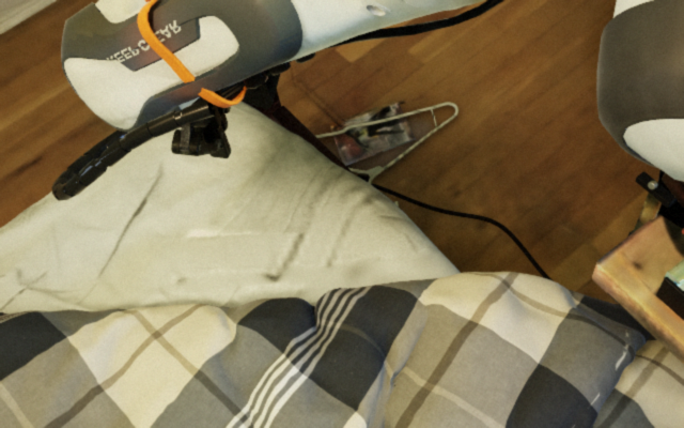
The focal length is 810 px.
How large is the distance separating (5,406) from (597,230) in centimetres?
119.0

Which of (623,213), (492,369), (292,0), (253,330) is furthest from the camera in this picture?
(623,213)

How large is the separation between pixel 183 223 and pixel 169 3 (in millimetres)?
579

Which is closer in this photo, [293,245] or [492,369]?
[492,369]

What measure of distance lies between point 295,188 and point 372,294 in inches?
7.95

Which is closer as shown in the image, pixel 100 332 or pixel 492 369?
pixel 492 369

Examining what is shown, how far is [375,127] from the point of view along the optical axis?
181.0 cm

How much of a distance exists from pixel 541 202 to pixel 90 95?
1.266 metres

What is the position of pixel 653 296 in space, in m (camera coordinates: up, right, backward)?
(-0.079, 0.298, -0.774)

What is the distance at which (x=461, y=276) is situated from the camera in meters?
0.860

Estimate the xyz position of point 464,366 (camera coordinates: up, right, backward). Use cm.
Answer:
(-14.4, 11.6, -76.8)

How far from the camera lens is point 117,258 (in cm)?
98.5

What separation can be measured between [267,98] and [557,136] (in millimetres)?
1196

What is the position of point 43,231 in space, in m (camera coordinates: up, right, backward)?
(-0.022, -0.373, -1.012)

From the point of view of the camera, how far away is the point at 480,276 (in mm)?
854

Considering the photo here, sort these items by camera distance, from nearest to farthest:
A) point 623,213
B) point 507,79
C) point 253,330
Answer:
point 253,330, point 623,213, point 507,79

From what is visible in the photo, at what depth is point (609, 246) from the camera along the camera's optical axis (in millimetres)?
1604

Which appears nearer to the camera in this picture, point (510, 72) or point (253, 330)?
point (253, 330)

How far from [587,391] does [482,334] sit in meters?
0.108

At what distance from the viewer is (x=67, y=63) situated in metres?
0.548

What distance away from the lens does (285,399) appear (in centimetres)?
77.0

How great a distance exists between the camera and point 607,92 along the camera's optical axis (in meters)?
0.299

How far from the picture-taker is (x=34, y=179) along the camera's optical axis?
1.853 metres
